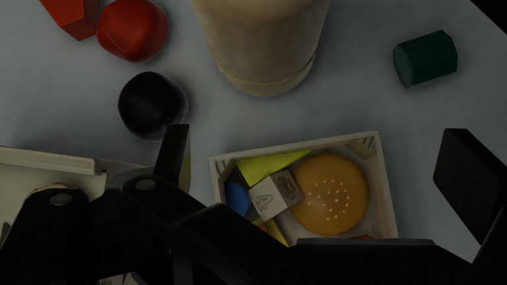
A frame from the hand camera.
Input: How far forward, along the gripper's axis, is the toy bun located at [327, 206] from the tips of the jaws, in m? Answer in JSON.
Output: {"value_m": 0.17}
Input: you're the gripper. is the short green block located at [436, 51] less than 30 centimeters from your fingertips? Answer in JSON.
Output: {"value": true}
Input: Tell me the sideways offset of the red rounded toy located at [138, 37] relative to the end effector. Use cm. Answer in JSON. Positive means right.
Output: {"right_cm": -11}
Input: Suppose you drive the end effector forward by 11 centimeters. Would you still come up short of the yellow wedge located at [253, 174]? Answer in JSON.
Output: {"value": true}
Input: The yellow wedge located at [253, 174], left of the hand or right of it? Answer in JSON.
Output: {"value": "left"}
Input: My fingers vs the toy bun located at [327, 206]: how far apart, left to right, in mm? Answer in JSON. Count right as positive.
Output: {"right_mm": 48}
